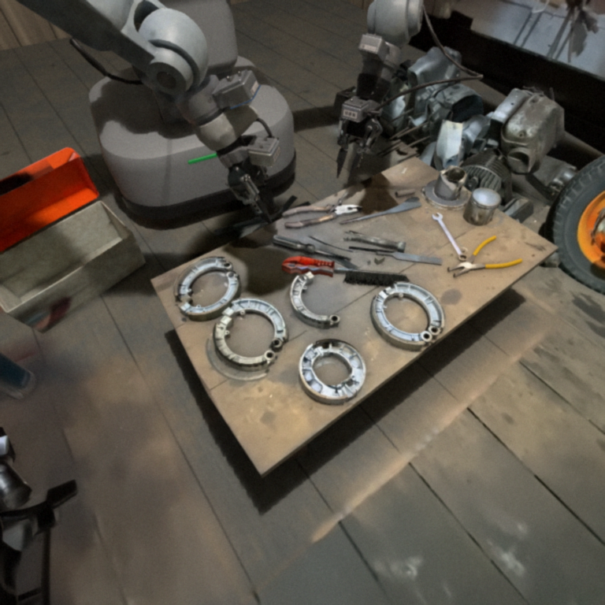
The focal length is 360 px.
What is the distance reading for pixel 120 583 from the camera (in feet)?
2.103

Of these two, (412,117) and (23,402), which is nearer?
(23,402)

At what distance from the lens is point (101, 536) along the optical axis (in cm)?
68.3

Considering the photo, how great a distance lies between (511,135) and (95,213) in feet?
3.682

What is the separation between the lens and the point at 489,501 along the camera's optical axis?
2.297 feet

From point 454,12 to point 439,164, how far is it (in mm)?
511

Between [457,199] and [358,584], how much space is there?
31.61 inches

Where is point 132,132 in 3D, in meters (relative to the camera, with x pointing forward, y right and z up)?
(0.994, -0.466, 0.466)

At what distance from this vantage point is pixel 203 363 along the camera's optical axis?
0.616 meters

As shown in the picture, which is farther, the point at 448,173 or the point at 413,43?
the point at 413,43

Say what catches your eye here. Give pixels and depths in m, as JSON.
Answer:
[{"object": "toolbox", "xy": [51, 292], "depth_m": 0.877}, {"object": "brake shoe", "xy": [303, 312], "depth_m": 0.658}]

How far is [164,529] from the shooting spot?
685mm

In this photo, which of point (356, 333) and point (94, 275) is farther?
point (94, 275)

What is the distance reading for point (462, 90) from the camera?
1.148m

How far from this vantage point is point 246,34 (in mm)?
2044

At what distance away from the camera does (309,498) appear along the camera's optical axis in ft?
2.318

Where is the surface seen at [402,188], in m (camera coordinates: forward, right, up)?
(0.880, 0.242, 0.277)

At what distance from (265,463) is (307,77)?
176.7 cm
